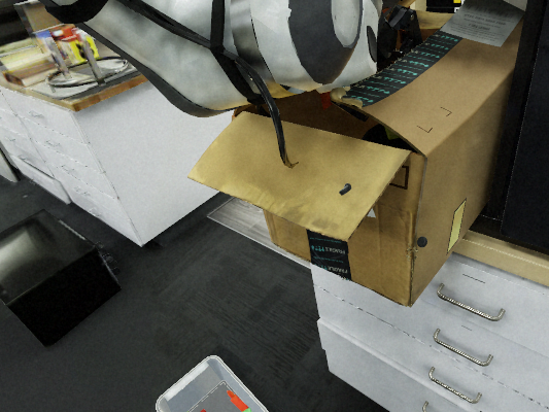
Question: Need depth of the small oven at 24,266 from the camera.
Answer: 168.8 cm.

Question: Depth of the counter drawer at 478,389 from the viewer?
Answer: 78.6 cm.

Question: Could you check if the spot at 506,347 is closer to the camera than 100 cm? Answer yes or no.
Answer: Yes.

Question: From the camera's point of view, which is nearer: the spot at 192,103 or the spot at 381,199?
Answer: The spot at 192,103.

